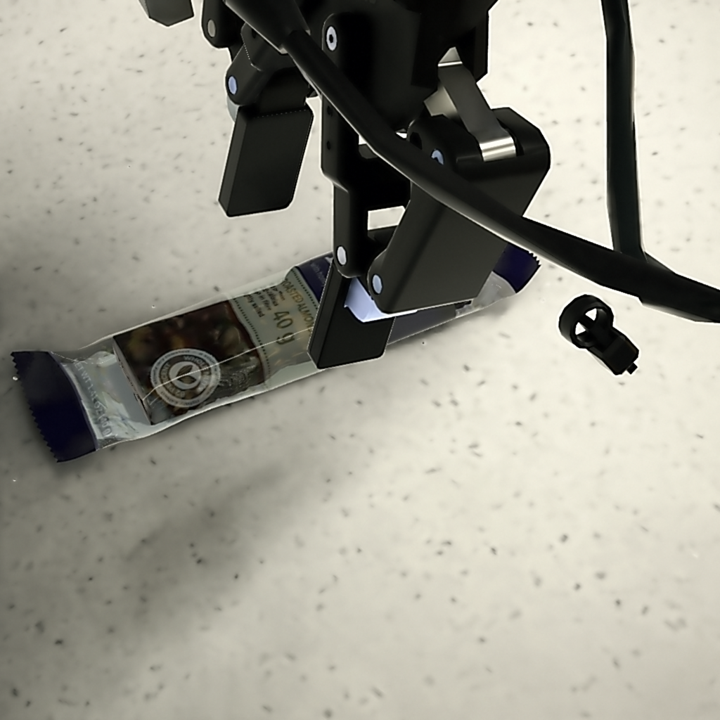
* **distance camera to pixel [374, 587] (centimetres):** 52
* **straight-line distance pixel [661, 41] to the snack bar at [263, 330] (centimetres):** 20
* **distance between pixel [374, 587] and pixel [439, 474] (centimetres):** 4
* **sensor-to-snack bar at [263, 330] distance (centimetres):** 56
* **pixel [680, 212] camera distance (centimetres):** 61
